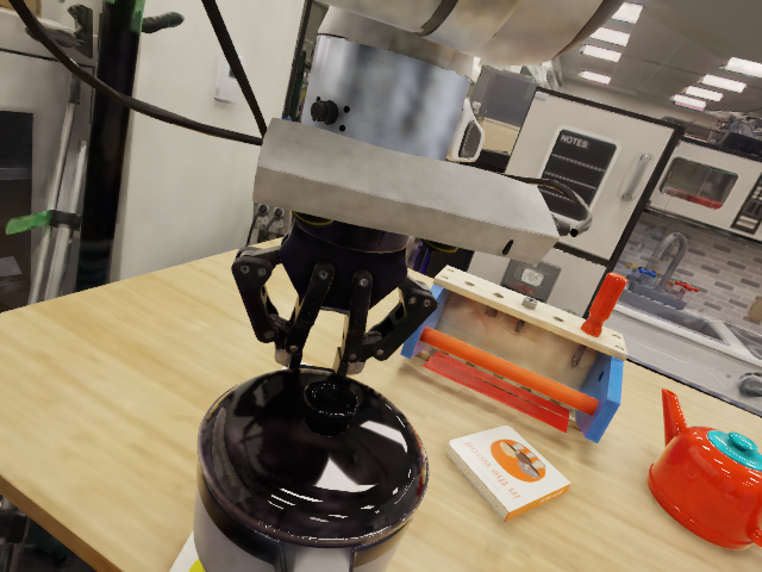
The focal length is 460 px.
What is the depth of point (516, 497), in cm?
43.5
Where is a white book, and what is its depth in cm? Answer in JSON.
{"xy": [495, 471], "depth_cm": 45.9}
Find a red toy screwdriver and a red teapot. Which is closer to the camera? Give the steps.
Red toy screwdriver: at (604, 311), depth ≈ 55.9 cm
Red teapot: at (722, 497), depth ≈ 45.7 cm
Depths: 45.7 < 55.9
Answer: red teapot
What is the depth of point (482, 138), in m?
0.316
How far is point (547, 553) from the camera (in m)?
0.403
